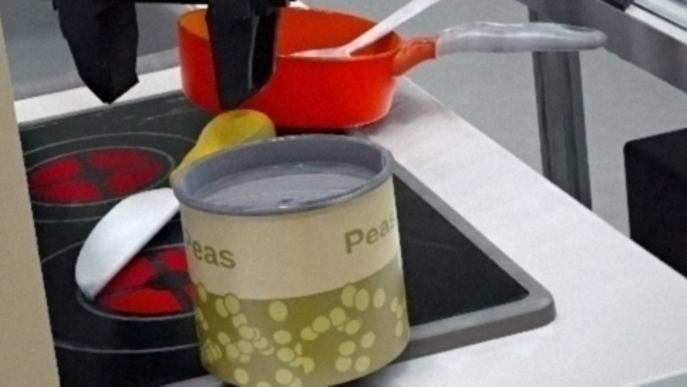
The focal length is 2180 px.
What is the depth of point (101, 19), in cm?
76.9
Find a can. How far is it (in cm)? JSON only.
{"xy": [282, 285], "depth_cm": 60.8}
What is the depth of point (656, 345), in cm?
63.3
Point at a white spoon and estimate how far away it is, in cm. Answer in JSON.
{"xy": [424, 2], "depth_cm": 87.2}
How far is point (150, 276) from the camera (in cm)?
71.3
